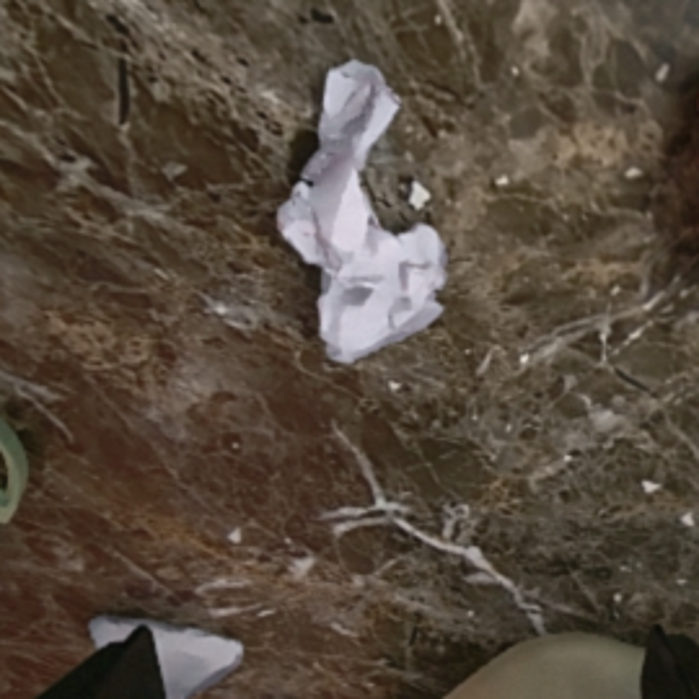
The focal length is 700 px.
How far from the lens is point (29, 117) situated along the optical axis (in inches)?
7.73

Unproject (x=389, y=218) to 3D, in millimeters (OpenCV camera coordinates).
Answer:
(13, -38, 203)

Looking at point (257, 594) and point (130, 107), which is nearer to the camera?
point (130, 107)

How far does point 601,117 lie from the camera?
181mm

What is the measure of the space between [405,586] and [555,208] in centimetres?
17.7

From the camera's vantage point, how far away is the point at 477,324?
221 mm

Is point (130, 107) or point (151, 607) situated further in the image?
point (151, 607)

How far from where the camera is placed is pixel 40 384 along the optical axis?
0.25 metres

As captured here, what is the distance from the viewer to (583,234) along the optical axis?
0.657 feet

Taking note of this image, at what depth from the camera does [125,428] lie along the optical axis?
25.4cm

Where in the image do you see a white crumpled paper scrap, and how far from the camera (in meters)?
(335, 223), 0.178 meters

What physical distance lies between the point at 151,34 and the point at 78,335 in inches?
3.75

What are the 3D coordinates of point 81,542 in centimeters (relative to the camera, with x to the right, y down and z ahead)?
(-9.9, 7.4, 28.8)

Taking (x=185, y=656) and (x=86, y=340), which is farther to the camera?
(x=185, y=656)

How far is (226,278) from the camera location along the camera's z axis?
0.22m

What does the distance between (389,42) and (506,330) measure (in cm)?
9.2

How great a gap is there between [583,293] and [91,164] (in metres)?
0.14

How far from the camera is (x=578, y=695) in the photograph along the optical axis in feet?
0.88
